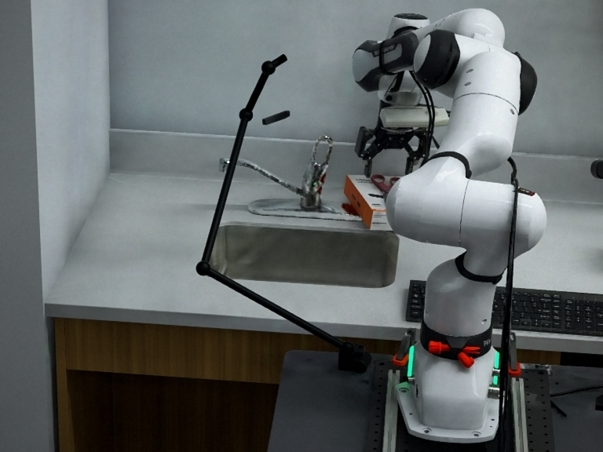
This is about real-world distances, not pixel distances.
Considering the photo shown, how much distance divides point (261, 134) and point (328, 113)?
0.153 metres

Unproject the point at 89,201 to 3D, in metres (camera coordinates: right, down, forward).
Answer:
(-0.434, -0.051, 3.600)

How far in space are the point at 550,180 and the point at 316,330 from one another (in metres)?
0.885

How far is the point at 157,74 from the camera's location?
3717 millimetres

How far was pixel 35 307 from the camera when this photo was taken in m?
3.241

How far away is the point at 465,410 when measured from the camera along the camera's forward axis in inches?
111.15

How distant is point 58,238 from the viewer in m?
3.332

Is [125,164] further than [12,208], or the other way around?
[125,164]

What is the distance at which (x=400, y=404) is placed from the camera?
2912 mm

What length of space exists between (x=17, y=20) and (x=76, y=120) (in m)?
0.443

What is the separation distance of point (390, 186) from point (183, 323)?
2.054ft

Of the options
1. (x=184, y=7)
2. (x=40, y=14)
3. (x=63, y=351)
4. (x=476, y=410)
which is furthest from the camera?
(x=184, y=7)

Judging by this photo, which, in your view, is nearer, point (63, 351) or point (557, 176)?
point (63, 351)

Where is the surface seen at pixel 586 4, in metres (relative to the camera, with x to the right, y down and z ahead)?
(0.576, -0.449, 3.565)

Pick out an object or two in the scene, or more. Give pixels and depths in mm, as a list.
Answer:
- faucet (310, 199): 3611 mm

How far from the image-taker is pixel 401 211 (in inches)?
110.07

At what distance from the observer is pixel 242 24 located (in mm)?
3653

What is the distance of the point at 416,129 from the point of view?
11.756 feet
